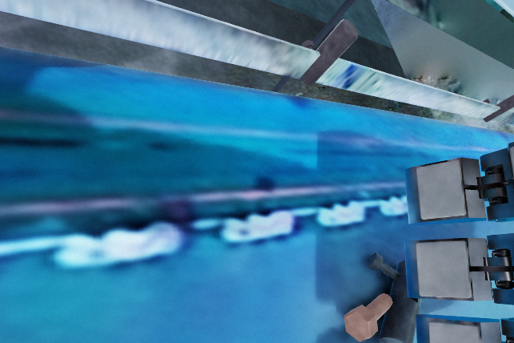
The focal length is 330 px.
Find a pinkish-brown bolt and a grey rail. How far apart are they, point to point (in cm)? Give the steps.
Pinkish-brown bolt: at (357, 323), depth ≈ 20.4 cm
Grey rail: at (218, 40), depth ≈ 25.5 cm
Difference in the image plane ≈ 22.5 cm
Depth difference = 25.5 − 20.4 = 5.1 cm
Total distance = √(difference in the image plane² + depth difference²) = √(22.5² + 5.1²) = 23.1 cm
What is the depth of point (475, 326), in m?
0.141
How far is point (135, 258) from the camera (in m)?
0.157
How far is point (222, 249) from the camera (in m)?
0.185
